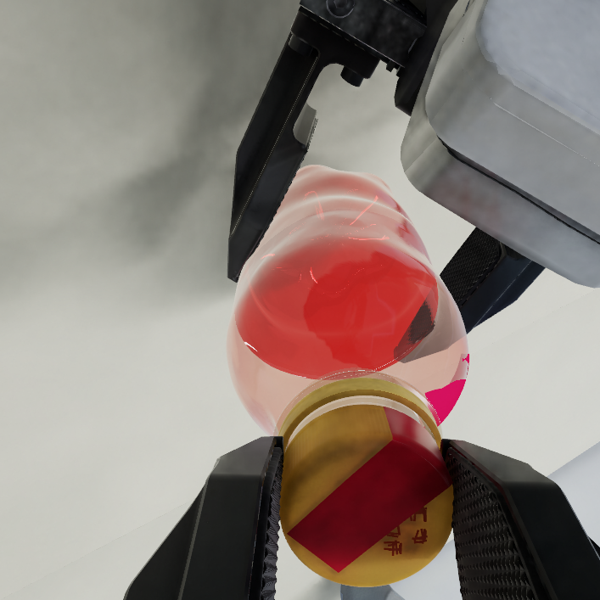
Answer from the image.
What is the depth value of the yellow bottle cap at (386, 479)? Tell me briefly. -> 93 millimetres or so.
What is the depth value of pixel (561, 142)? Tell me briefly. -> 76 millimetres or so.
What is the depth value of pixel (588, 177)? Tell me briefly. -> 78 millimetres or so.
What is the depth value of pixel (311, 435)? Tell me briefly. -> 99 millimetres or so.
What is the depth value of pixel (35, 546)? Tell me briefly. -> 274 millimetres or so.
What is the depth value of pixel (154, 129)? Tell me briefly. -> 192 millimetres or so.
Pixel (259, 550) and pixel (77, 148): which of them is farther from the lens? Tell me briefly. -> That would be pixel (77, 148).
